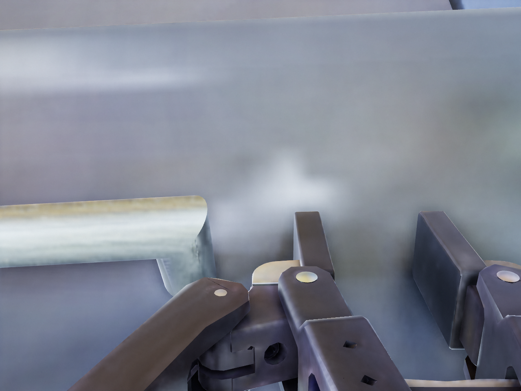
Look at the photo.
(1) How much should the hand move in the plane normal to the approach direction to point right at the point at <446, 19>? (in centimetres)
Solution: Move 4.6 cm to the right and 5.6 cm up.
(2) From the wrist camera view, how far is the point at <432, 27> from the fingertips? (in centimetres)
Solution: About 11.1 cm from the point at <432, 27>.
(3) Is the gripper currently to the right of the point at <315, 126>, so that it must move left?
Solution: Yes.
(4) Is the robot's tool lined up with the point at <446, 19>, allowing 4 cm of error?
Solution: No.
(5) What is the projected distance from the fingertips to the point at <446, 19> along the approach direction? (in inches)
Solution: Still 3.6 in.
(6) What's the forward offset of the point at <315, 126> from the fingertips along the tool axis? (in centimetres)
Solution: It's 4.6 cm.
